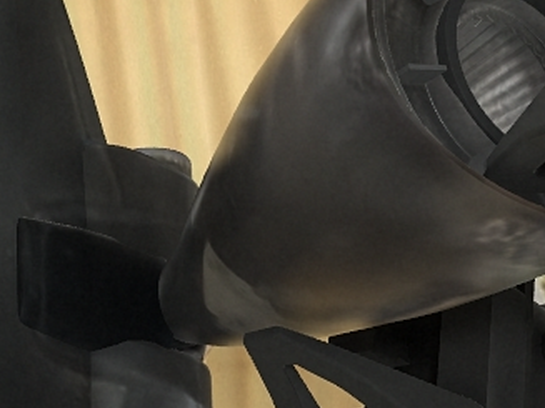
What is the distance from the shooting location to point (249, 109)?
563mm

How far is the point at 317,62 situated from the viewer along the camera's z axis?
20.25 inches

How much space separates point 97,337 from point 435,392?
113mm

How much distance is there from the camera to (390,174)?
50.4 centimetres

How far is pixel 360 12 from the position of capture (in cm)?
50.2

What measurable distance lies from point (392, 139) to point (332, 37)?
3.3 centimetres

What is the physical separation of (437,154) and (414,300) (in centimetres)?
8.1

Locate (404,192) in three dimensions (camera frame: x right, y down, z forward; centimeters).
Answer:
(3.4, -0.3, 50.6)

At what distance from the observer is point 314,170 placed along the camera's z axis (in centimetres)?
52.4

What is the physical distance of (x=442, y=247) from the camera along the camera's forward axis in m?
0.52

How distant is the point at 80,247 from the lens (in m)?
0.66

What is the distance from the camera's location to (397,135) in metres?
0.50

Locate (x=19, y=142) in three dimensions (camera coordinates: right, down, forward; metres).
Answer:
(-0.084, -0.020, 0.659)
